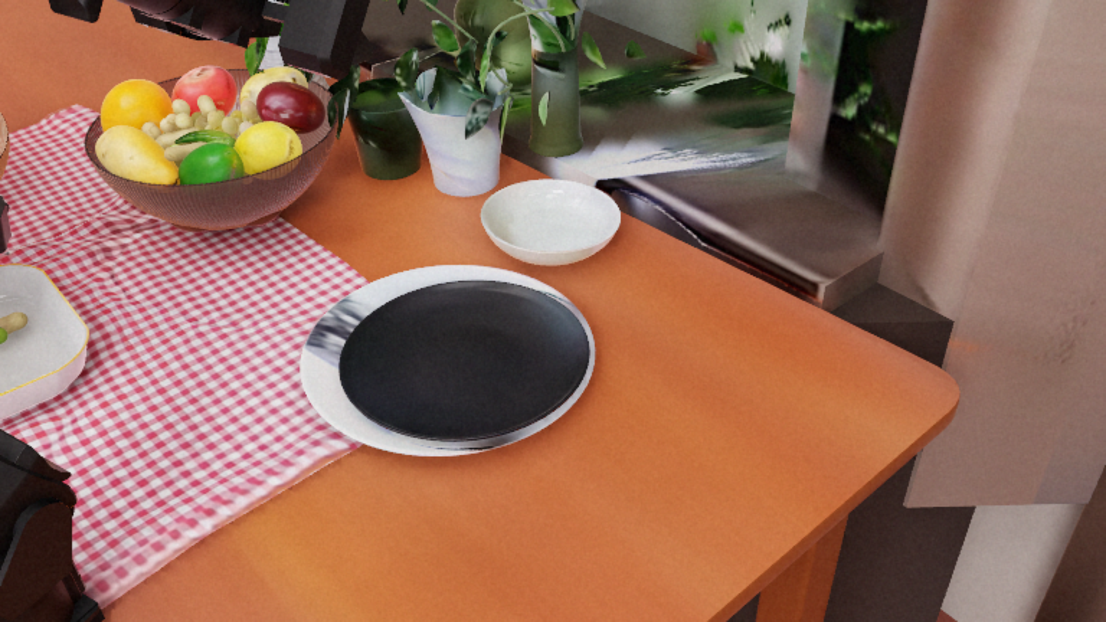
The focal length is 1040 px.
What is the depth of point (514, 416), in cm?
86.3
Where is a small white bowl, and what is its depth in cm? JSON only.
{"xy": [530, 226], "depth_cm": 111.7}
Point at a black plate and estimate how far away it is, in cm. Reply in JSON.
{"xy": [461, 362], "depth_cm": 93.0}
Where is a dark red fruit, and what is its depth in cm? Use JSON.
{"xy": [310, 114], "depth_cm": 106.7}
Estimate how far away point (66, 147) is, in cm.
128.3
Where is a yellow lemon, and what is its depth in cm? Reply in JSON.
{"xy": [265, 153], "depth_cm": 101.5}
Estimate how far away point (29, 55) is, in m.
1.509
